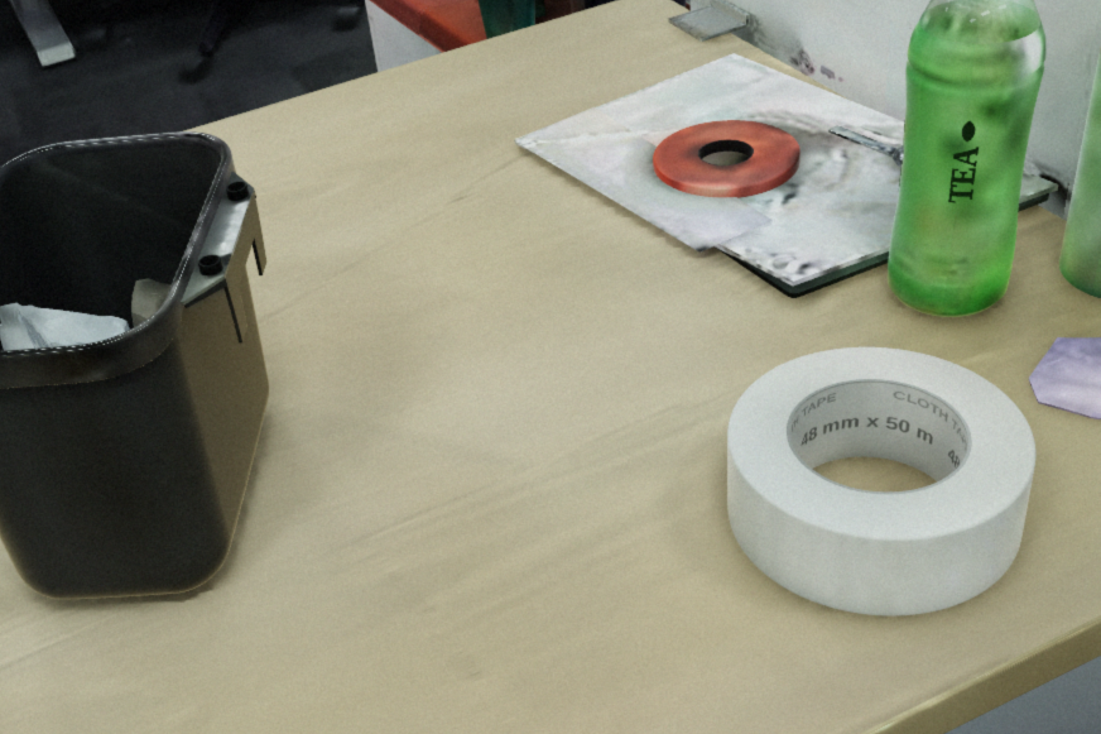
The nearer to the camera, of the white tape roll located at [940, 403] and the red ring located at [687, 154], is the white tape roll.
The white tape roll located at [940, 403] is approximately 129 mm in width.
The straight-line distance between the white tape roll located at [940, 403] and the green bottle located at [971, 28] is 188 mm.
